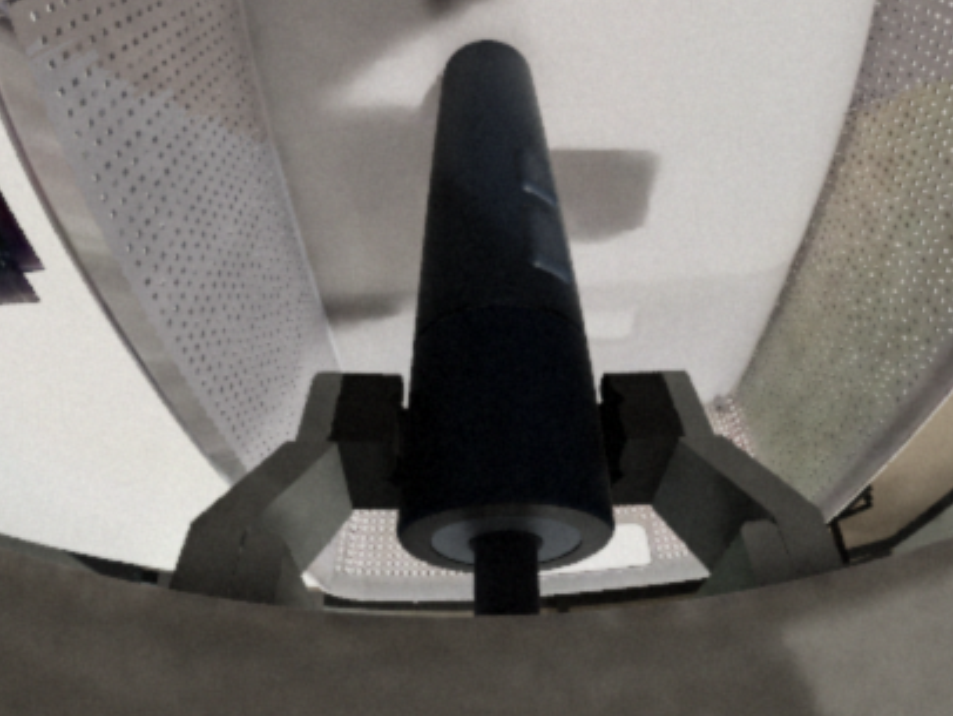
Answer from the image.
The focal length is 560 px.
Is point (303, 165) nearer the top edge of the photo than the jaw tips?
Yep.

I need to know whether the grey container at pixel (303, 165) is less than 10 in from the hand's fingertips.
Yep.

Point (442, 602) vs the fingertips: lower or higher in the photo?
Lower.

